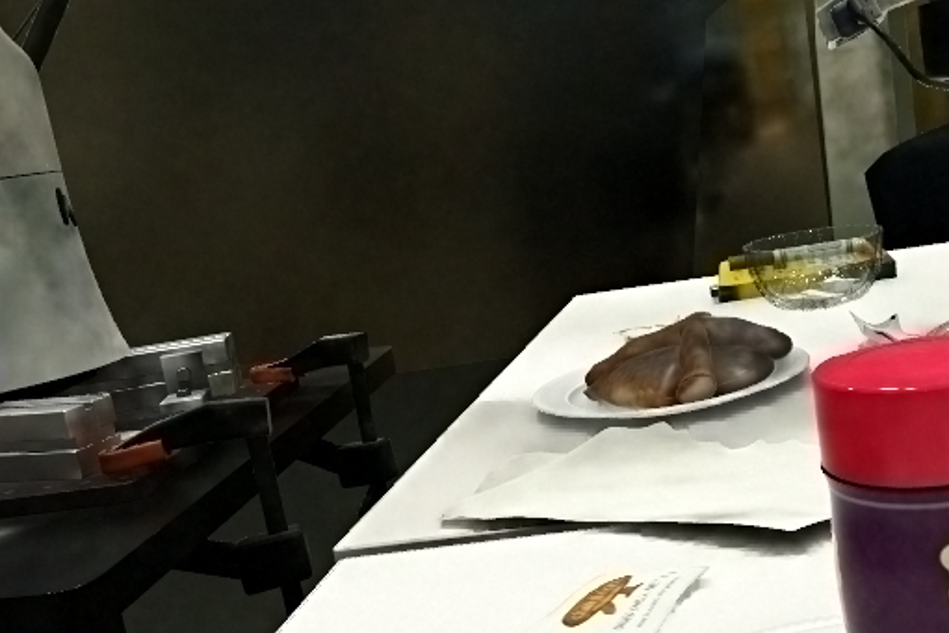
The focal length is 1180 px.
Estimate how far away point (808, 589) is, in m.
0.451
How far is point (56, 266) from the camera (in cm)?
82.5
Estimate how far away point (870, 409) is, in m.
0.247
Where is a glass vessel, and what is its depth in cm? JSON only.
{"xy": [814, 283], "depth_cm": 98.9}
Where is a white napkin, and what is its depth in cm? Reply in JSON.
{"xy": [749, 492], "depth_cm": 56.2}
